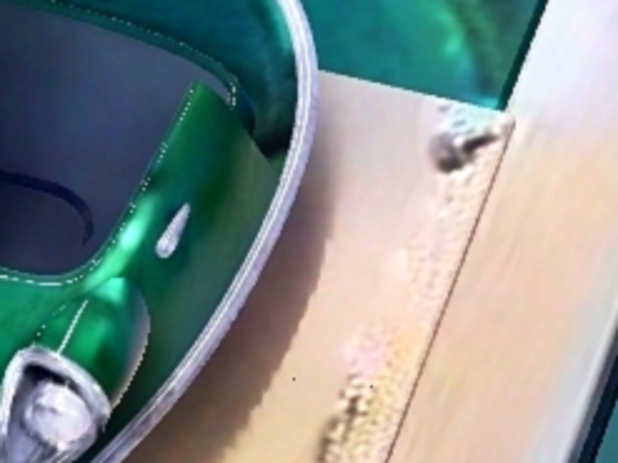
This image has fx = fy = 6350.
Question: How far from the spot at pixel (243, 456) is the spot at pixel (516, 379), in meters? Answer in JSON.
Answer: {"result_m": 0.06}

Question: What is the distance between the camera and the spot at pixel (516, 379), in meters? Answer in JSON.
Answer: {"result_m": 1.26}

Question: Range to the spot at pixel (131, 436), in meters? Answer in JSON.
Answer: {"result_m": 1.21}

